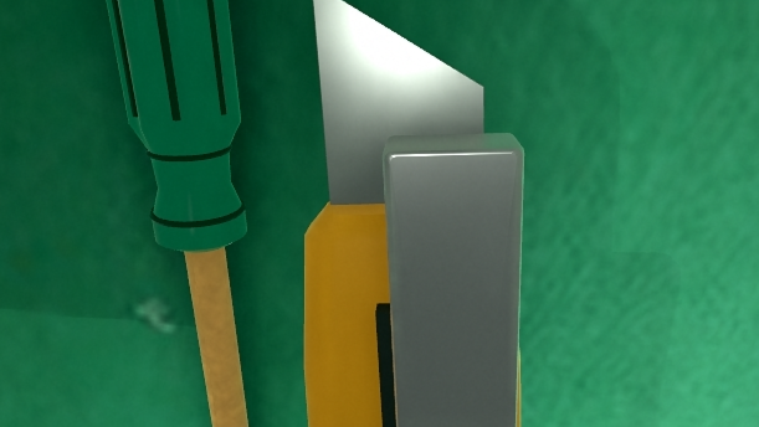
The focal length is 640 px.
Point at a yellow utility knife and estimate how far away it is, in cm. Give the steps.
Pixel: (399, 261)
Edges: (304, 302), (520, 303)
Size in the image = √((520 - 304)² + (303 - 302)²) = 216 px
Physical size ≈ 2.5 cm
Depth = focal length × physical size / size in the image = 640 × 2.5 / 216 = 7.4 cm
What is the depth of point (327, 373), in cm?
7.6
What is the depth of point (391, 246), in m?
0.068
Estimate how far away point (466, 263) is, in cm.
6.9
